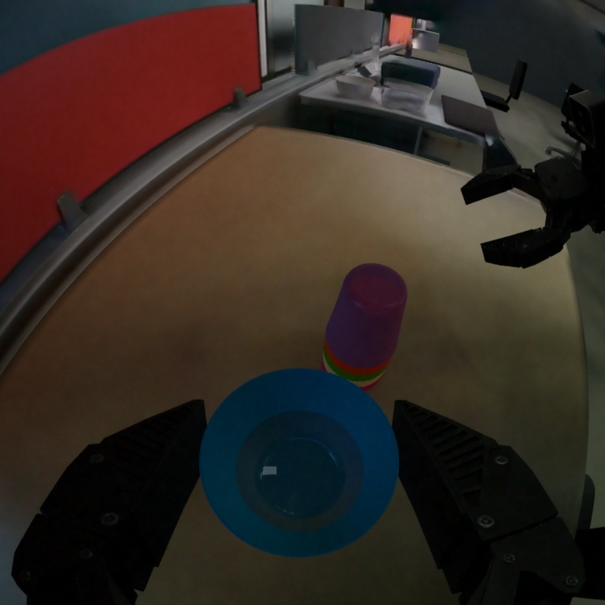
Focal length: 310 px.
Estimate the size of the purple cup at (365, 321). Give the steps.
Actual span ≈ 10.2 cm
Edges: (351, 366), (385, 265)
Apparent span = sqrt((385 - 351)^2 + (366 - 265)^2) = 107 px
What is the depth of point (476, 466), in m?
0.072
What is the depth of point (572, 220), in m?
0.258
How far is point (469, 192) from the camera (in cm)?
36.4
